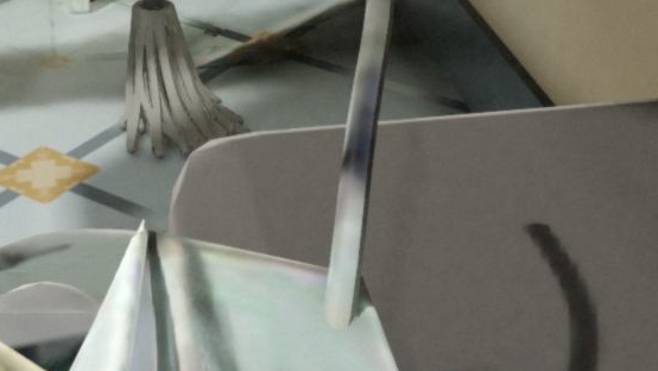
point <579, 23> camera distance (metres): 1.20
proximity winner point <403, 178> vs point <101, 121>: point <403, 178>
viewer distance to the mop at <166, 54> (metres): 1.46
